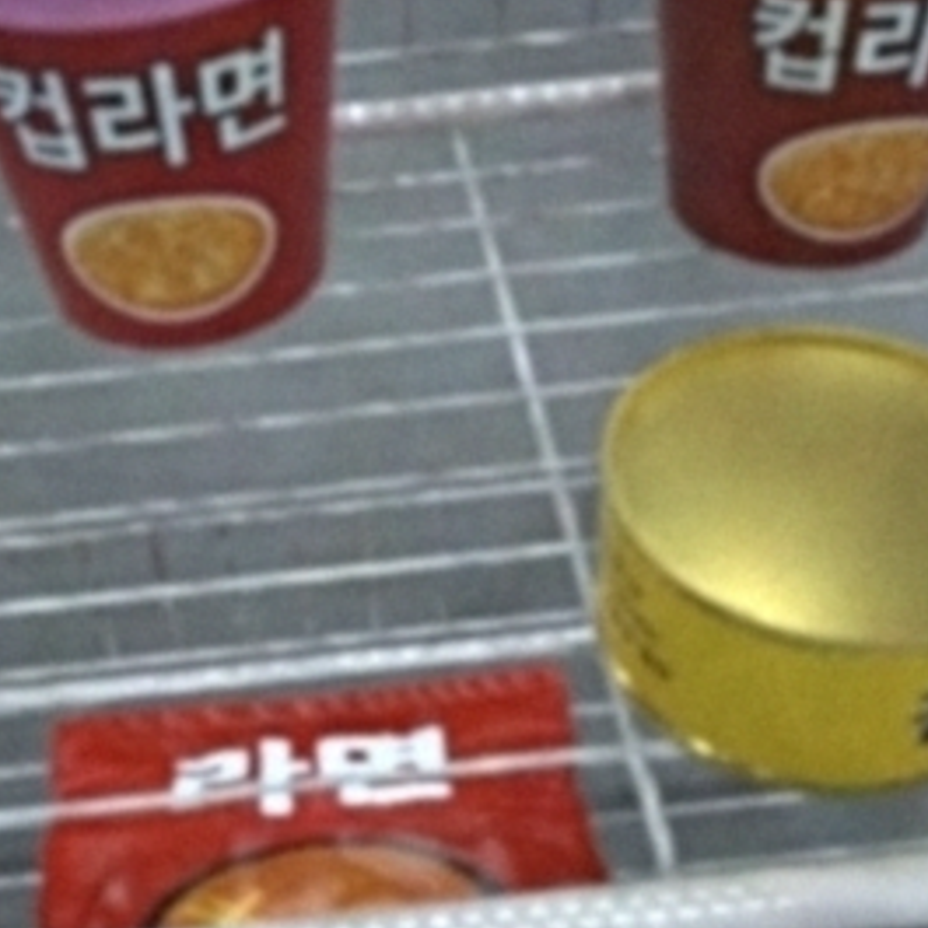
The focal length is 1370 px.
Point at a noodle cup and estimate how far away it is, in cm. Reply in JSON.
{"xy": [793, 131], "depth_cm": 30.7}
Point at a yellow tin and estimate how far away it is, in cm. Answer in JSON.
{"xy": [751, 625], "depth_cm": 20.5}
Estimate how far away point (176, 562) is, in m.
0.71
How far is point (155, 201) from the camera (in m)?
0.30
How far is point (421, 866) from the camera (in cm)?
45.6
